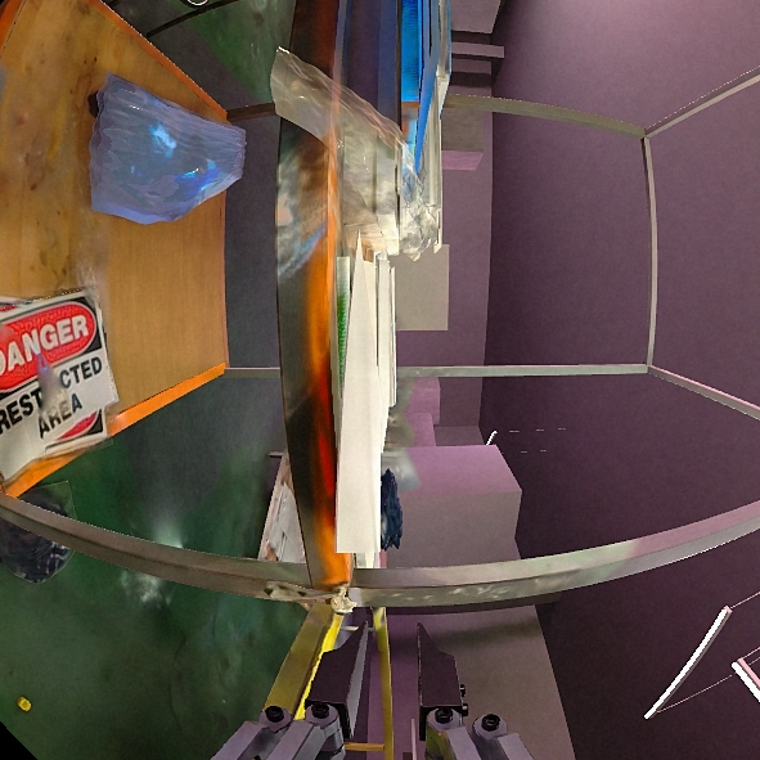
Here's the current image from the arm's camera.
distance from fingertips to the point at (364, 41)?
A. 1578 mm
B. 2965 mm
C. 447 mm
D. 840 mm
C.
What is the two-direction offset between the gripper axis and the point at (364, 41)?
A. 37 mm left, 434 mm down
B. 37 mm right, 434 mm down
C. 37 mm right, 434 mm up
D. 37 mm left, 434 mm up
D.
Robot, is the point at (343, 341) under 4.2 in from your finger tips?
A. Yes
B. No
B.
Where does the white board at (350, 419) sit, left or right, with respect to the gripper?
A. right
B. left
B.
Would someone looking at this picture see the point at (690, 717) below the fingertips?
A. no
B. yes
B.
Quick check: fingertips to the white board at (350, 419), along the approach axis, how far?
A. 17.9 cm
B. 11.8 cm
B.
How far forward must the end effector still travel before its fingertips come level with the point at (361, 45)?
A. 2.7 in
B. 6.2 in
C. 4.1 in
C.
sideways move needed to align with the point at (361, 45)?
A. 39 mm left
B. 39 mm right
A.
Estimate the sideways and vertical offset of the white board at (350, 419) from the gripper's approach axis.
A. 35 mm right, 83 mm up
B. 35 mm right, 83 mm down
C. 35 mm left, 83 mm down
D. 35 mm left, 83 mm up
D.
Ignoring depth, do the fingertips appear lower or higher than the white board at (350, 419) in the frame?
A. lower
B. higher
A.
